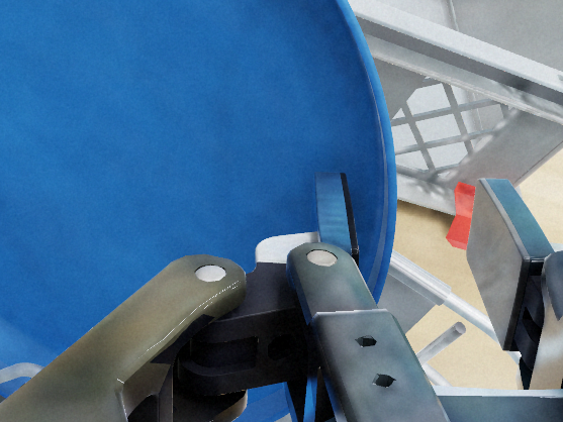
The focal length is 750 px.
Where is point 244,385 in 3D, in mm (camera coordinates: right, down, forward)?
(-6, 29, 125)

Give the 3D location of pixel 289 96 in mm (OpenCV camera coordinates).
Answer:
(2, -28, 184)

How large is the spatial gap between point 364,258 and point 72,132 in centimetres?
9.0

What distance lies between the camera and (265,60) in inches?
7.17

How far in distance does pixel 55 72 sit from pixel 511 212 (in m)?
0.128

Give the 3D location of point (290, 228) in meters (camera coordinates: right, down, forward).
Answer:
(0.002, 0.005, 0.200)

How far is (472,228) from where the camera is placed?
0.562ft

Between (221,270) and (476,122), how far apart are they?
436 mm

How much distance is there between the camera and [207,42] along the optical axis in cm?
18.6

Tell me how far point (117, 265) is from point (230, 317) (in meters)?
0.116

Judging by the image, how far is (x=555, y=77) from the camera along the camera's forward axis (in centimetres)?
37.6

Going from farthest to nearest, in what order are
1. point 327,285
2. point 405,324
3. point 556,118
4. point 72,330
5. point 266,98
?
point 556,118 → point 405,324 → point 72,330 → point 266,98 → point 327,285

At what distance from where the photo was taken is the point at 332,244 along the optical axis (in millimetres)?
129

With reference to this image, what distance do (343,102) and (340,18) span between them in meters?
0.020

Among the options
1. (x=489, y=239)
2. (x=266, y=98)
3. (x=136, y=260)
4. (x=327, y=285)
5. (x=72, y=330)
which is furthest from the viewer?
(x=72, y=330)

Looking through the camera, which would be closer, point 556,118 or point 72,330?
point 72,330

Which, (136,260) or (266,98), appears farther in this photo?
(136,260)

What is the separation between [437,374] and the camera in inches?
10.78

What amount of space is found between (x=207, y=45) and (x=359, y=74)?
0.040 meters

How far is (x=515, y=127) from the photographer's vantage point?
1.367 ft

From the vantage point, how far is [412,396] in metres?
0.089

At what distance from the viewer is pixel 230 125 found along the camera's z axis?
0.193 metres

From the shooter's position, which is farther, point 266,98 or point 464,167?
point 464,167
